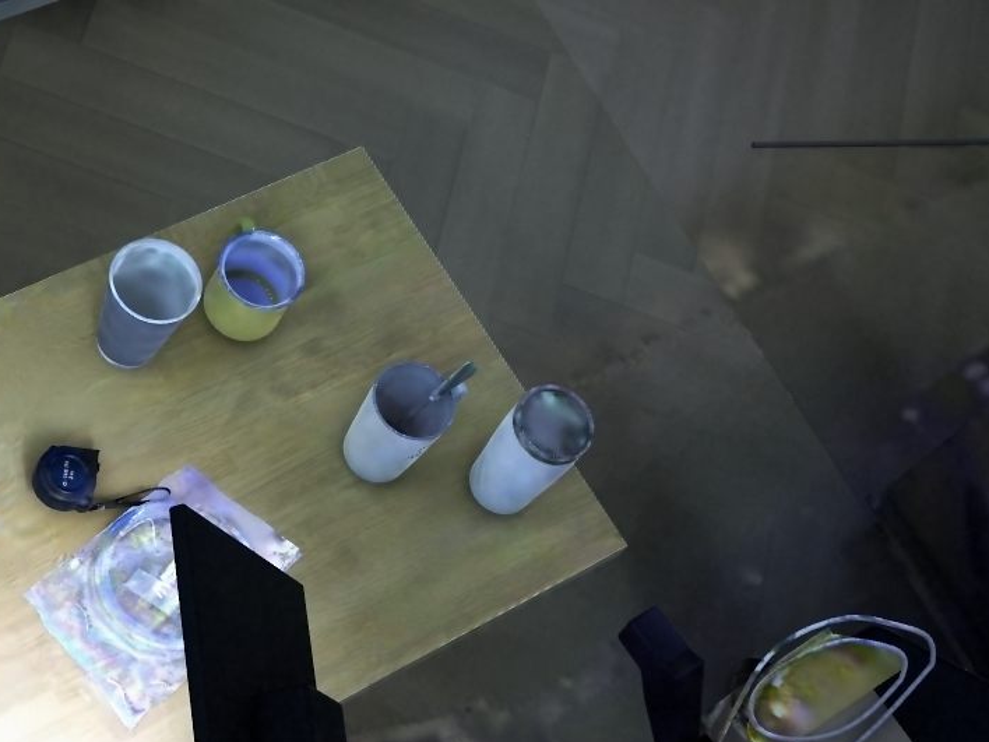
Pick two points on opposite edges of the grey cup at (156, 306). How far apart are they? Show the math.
Real size ≈ 8.5 cm
Edge pixels: (104, 295), (189, 313)
Apparent size = √((189 − 104)² + (313 − 295)²) = 87 px
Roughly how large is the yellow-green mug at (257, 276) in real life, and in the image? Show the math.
Real size ≈ 11.4 cm
Edge pixels: (228, 336), (278, 236)
Apparent size = √((278 − 228)² + (336 − 236)²) = 112 px
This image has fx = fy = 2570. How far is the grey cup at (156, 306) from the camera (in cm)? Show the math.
Distance from the camera = focal length × real size / apparent size = 2570 × 8.5 / 87 = 251.1 cm
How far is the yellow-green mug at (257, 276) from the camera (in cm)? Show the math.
Distance from the camera = focal length × real size / apparent size = 2570 × 11.4 / 112 = 261.6 cm
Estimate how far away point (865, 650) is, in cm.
285.3
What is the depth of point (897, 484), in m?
3.461
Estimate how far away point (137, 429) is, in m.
2.528
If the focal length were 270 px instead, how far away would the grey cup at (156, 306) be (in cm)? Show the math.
Distance from the camera = focal length × real size / apparent size = 270 × 8.5 / 87 = 26.4 cm
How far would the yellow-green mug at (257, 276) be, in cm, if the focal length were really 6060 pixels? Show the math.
Distance from the camera = focal length × real size / apparent size = 6060 × 11.4 / 112 = 616.8 cm
